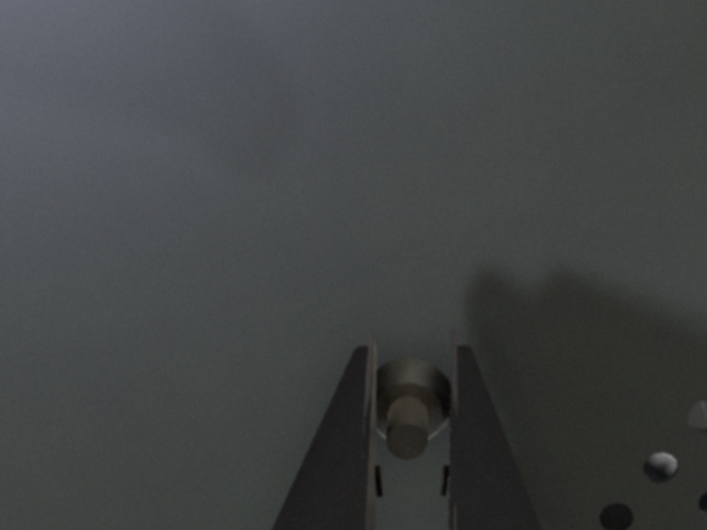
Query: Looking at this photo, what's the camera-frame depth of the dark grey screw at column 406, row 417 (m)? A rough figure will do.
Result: approximately 0.10 m
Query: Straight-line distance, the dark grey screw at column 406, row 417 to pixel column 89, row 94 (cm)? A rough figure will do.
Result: approximately 5 cm
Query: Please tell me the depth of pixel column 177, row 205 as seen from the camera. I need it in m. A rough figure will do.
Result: approximately 0.12 m
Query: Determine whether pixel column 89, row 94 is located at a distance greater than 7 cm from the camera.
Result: yes
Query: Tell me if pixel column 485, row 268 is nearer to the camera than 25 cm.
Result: yes
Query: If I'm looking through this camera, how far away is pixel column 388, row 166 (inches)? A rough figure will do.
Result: approximately 5 in
